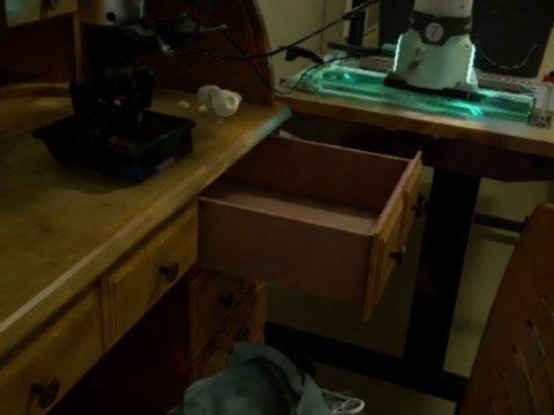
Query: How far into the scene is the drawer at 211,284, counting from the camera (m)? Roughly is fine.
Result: 1.17
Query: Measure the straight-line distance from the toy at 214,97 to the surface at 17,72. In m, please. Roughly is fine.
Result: 0.46
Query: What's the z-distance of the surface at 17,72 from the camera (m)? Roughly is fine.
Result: 1.35
